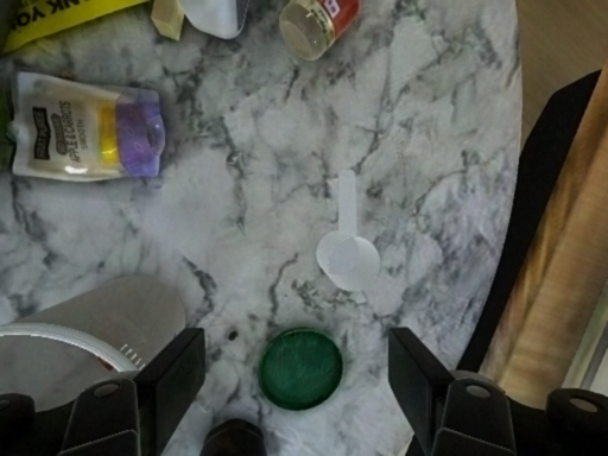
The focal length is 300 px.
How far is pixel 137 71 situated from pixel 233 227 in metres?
0.152

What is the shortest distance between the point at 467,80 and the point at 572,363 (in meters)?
0.301

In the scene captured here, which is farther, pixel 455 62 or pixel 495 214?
pixel 495 214

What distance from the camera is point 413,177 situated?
0.983ft

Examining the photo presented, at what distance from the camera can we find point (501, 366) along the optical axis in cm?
29.2

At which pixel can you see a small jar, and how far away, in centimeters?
(310, 19), 22.3 centimeters

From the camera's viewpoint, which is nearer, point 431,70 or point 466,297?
point 431,70

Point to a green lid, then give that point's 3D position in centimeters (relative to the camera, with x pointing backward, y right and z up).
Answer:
(299,368), at (-30.1, -0.4, -14.2)

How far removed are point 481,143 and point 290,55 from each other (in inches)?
8.30

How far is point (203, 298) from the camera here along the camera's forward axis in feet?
0.918

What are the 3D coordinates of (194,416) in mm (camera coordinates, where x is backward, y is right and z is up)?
(-292, -108, -185)

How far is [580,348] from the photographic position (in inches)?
11.54

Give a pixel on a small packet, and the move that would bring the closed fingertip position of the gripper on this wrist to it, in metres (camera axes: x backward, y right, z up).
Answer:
[70, 115], offset (-0.102, -0.171, 0.130)

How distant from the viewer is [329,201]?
0.288 m

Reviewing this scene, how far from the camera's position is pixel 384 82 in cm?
28.3

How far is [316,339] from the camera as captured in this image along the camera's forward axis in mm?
301

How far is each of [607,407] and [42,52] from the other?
0.365 metres

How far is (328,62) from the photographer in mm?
272

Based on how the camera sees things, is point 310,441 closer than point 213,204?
No

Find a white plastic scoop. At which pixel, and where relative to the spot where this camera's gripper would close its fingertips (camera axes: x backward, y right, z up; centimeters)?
[352,258], offset (-17.8, 5.1, 1.6)

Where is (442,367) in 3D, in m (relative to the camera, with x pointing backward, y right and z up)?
(-0.081, 0.038, -0.038)
